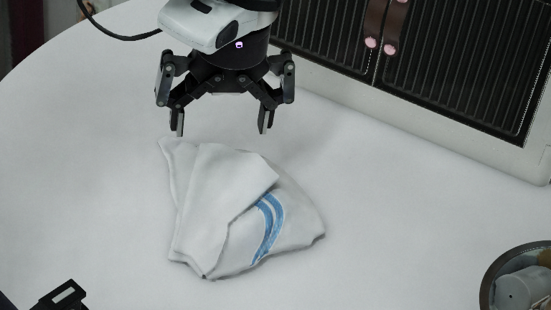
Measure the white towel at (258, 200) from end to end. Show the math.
Real size ≈ 14.8 cm
Edges: (176, 208), (309, 196)
Size in the image = √((309 − 176)² + (208 − 196)²) = 134 px
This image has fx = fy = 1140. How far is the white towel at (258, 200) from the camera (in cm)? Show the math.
Distance from the camera = focal length × real size ÷ size in the image = 1140 × 14.8 ÷ 134 = 125.9 cm
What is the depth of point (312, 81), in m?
1.425
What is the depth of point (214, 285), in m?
1.191
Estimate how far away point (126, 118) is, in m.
1.365
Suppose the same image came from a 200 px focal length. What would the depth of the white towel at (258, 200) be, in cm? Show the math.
Distance from the camera = focal length × real size ÷ size in the image = 200 × 14.8 ÷ 134 = 22.1 cm
